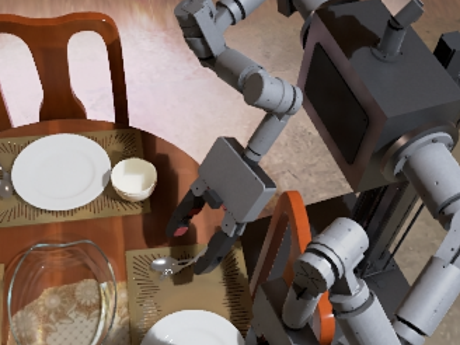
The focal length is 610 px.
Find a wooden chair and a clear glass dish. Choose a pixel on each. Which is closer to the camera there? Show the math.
Wooden chair: pixel (65, 105), depth ≈ 177.3 cm
Clear glass dish: pixel (44, 292), depth ≈ 147.6 cm
Comparison: 147.6 < 177.3
Closer: clear glass dish
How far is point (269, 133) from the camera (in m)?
1.267
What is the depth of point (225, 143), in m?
1.341
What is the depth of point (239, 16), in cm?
137.5
